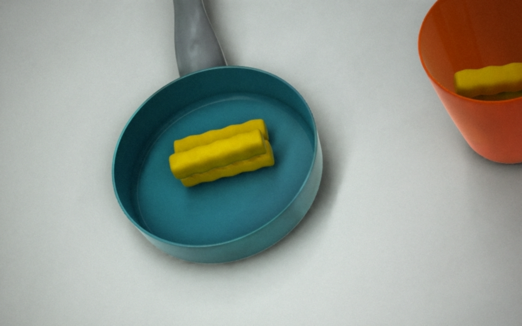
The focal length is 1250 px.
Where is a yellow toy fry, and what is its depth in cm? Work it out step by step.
Position in the image: (496, 83)
Opposite edges: (486, 66), (490, 94)
Apparent size = sqrt((490 - 486)^2 + (94 - 66)^2) = 28 px
Physical size: about 1.4 cm
Depth = focal length * physical size / apparent size = 1250 * 1.4 / 28 = 62.5 cm
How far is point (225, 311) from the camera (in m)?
0.652
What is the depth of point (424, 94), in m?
0.692
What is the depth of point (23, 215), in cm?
71.7
